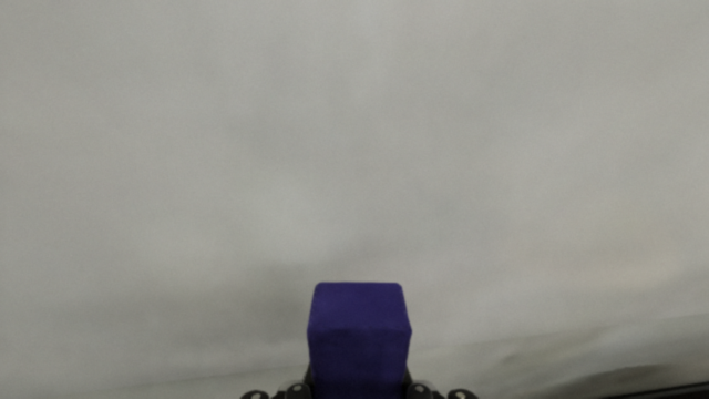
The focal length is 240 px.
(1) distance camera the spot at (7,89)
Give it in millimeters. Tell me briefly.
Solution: It's 144 millimetres away.
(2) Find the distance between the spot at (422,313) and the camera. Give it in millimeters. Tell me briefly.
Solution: It's 356 millimetres away.
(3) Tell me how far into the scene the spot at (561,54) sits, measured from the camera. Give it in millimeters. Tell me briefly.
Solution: The camera is 168 millimetres from the spot at (561,54).
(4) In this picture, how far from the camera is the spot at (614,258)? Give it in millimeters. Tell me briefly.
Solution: That's 328 millimetres.
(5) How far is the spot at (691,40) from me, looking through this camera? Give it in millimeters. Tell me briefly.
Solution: Estimated at 172 millimetres.
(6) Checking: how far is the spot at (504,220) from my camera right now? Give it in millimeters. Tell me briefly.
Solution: The depth is 259 millimetres.
